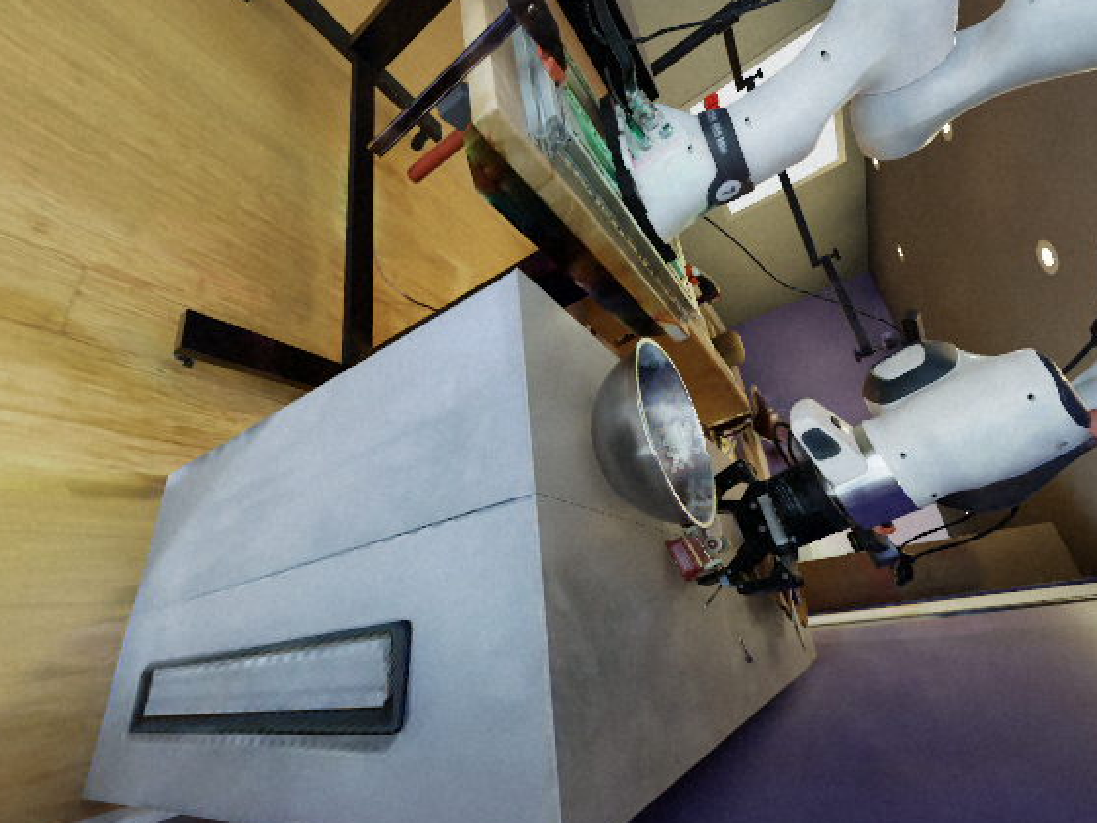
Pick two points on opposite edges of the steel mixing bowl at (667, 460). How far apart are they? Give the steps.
True size ≈ 15.8 cm
Edges: (621, 359), (675, 523)
Apparent size = √((675 − 621)² + (523 − 359)²) = 173 px
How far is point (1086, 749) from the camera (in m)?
0.40
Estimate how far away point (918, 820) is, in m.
0.32
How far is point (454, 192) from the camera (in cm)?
185.6
